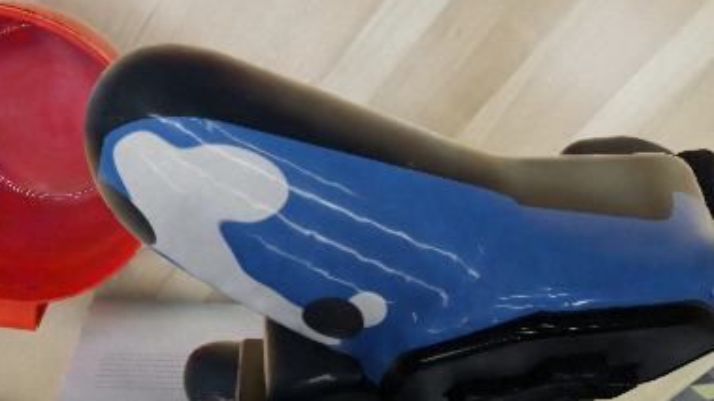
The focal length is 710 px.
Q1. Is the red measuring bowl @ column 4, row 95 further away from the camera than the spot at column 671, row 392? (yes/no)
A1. No

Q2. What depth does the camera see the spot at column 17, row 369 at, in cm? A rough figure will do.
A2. It's roughly 43 centimetres from the lens.

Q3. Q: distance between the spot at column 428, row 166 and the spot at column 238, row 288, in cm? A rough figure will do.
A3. Around 3 centimetres, point to point.

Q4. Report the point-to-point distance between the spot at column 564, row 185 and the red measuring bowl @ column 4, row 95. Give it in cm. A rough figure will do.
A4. Roughly 34 centimetres.

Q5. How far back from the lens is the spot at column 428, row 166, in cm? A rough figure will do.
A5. 9 centimetres from the camera.

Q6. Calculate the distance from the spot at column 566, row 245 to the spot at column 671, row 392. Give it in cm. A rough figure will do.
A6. roughly 47 centimetres

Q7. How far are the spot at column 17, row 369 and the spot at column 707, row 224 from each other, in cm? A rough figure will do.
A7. My estimate is 44 centimetres.

